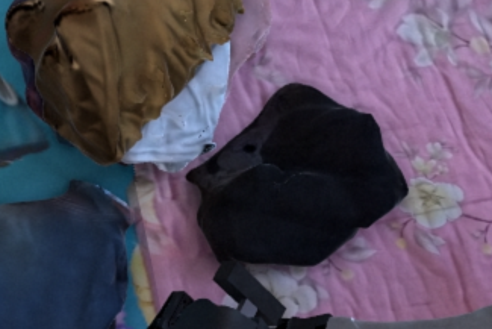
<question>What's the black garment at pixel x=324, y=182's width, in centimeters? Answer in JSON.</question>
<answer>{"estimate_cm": 27}</answer>
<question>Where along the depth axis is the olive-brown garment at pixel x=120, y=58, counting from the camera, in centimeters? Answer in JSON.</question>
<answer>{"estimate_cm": 131}</answer>
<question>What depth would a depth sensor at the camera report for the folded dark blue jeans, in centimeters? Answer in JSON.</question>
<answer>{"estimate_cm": 132}</answer>
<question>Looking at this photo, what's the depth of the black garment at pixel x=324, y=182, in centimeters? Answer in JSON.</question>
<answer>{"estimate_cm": 140}</answer>
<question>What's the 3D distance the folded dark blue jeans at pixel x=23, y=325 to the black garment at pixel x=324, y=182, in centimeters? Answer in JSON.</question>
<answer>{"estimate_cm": 42}</answer>
